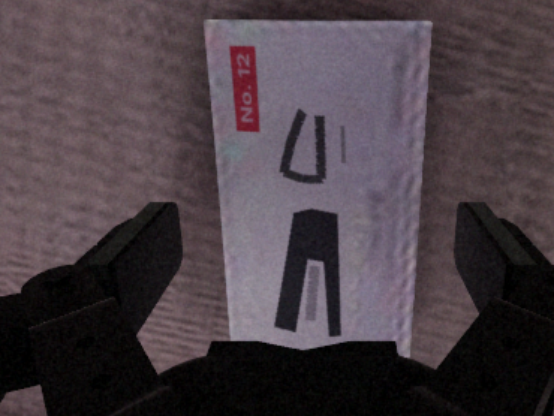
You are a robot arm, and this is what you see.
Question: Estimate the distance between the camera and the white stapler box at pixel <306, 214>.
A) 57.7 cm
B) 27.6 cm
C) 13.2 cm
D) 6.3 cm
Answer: C

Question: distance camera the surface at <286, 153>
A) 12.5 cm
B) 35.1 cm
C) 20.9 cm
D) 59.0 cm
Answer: A

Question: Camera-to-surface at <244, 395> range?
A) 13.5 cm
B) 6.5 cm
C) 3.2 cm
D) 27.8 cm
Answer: B

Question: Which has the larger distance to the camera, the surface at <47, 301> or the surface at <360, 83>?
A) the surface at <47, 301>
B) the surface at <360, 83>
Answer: B

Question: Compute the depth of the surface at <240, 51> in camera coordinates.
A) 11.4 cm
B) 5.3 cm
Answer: A

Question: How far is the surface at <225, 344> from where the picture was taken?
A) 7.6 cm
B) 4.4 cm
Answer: A

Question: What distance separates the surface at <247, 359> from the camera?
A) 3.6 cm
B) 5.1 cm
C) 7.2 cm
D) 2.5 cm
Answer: C

